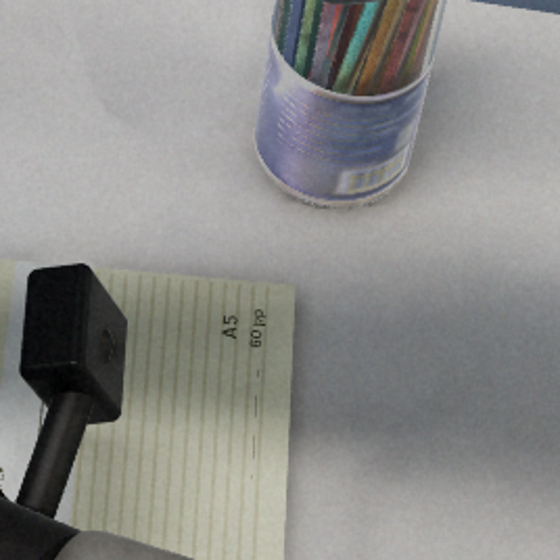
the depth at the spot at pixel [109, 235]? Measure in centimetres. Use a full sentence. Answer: Along the camera's viewing axis, the spot at pixel [109, 235] is 100.0 cm out.
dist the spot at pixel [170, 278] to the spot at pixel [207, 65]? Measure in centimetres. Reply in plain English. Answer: Straight-line distance, the spot at pixel [170, 278] to the spot at pixel [207, 65]: 11.8 cm.
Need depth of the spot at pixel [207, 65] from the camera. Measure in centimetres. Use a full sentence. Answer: The camera sees the spot at pixel [207, 65] at a depth of 105.5 cm.
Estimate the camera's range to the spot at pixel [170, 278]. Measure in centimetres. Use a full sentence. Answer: The depth of the spot at pixel [170, 278] is 98.0 cm.
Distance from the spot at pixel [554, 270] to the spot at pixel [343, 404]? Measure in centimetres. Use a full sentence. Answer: The Euclidean distance from the spot at pixel [343, 404] to the spot at pixel [554, 270] measures 11.3 cm.
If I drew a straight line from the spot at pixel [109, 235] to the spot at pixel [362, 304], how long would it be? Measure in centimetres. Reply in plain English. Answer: Straight-line distance, the spot at pixel [109, 235] to the spot at pixel [362, 304]: 10.6 cm.
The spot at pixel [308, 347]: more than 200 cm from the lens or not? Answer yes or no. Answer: No
